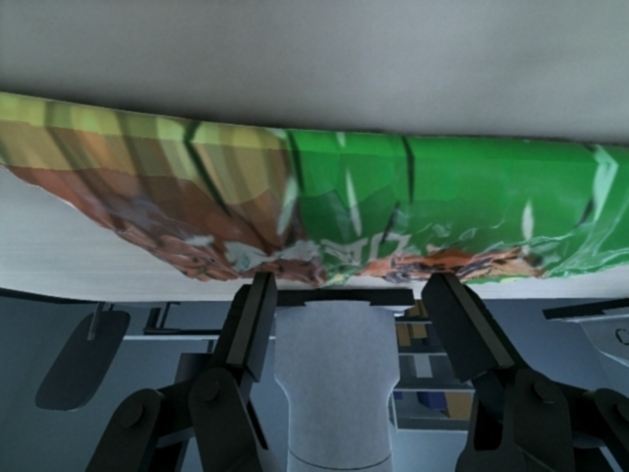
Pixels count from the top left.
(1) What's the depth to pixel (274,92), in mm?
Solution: 53 mm
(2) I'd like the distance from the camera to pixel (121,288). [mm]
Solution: 250 mm
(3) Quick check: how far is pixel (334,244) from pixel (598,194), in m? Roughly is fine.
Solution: 0.08 m
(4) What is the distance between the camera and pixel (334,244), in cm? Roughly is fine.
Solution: 7 cm
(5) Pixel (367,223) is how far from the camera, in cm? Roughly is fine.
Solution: 7 cm
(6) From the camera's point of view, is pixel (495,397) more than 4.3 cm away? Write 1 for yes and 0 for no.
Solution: 1
